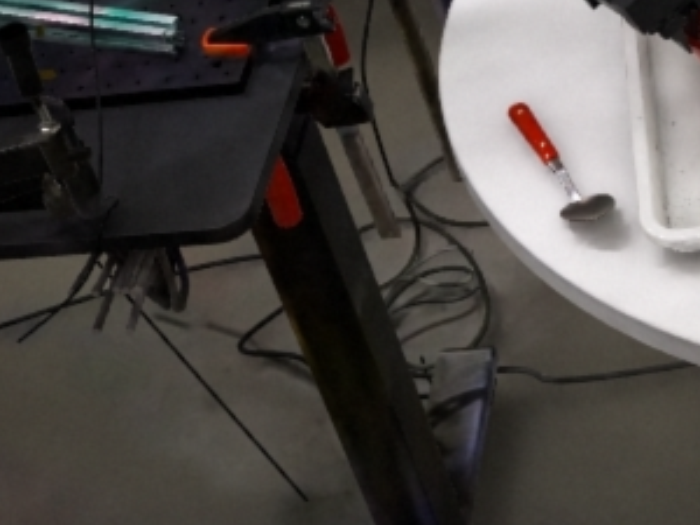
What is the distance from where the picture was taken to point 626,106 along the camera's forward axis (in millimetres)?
1516

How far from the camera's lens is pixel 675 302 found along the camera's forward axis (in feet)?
4.399

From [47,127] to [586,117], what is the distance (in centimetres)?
44.0

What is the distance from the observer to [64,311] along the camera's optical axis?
272.0 centimetres

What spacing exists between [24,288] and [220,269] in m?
0.297

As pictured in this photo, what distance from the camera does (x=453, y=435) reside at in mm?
2246

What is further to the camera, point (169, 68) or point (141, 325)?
point (141, 325)

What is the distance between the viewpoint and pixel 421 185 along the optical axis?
2717 millimetres

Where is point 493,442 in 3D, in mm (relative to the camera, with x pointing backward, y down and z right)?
(-2322, 217, 174)

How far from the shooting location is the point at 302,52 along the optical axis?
1519 millimetres

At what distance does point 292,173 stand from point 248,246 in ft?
3.326

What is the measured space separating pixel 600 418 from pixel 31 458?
0.745 m

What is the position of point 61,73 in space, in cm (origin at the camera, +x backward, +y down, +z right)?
(-156.9, -15.4, -23.4)

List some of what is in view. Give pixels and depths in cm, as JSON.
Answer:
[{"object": "spoon", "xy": [526, 120], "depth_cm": 151.6}]

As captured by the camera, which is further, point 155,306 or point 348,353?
point 155,306

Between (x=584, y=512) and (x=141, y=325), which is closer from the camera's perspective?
(x=584, y=512)

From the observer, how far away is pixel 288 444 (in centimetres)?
241.2

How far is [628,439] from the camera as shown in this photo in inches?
89.22
